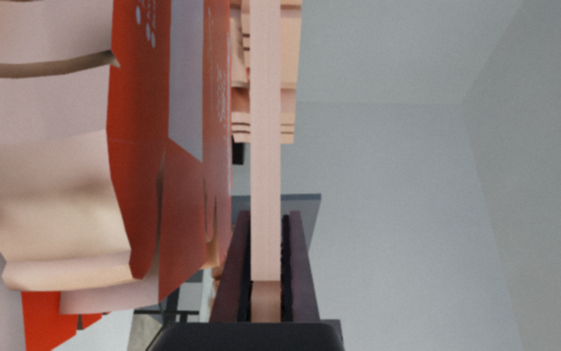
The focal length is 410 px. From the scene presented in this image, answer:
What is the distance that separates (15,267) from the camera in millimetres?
139

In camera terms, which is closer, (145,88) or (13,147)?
(13,147)

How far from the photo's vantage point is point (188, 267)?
244mm

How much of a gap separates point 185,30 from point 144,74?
9.7cm

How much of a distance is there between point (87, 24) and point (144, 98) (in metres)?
0.04

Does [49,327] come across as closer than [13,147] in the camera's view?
No

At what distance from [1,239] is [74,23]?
73mm

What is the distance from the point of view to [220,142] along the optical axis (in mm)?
427

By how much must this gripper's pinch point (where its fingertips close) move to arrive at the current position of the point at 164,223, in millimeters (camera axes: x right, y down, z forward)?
(-49, -2, 36)

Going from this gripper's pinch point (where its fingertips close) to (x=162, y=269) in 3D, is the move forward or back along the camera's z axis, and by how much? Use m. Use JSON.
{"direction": "forward", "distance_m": 0.031}

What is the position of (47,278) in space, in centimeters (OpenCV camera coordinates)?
(-7.9, 3.5, 14.0)

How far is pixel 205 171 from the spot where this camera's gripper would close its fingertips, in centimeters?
17.9

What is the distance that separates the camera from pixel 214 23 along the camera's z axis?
0.38 meters

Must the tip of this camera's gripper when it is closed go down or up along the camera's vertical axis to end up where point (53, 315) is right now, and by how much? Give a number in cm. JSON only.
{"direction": "down", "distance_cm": 3.4}

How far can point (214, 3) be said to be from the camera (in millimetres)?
381

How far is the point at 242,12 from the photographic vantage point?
1.994 feet

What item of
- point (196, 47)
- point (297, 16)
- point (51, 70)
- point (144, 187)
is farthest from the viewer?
point (297, 16)

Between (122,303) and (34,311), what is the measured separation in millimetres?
33

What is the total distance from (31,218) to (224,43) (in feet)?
1.26

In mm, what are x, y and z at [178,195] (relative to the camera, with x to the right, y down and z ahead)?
(-55, 11, 220)

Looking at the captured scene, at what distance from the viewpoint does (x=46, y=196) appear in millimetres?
125

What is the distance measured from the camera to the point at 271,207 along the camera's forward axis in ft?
0.36

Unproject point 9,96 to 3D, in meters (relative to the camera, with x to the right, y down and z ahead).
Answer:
(-0.081, -0.023, 0.122)

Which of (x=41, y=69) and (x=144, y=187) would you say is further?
(x=144, y=187)

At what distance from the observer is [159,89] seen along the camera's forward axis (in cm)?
18.1

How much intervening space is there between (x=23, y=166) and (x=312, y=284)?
0.300 feet

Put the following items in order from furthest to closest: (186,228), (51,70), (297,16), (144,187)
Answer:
(297,16) > (186,228) > (144,187) > (51,70)
